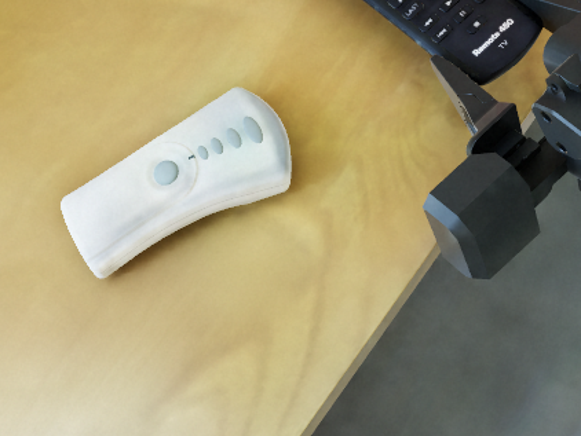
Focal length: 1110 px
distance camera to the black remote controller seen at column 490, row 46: 57.3 cm
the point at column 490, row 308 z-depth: 80.6 cm
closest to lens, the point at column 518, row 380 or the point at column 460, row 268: the point at column 460, row 268
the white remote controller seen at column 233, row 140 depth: 59.0 cm
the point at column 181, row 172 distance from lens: 58.7 cm
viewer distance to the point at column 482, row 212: 50.0 cm
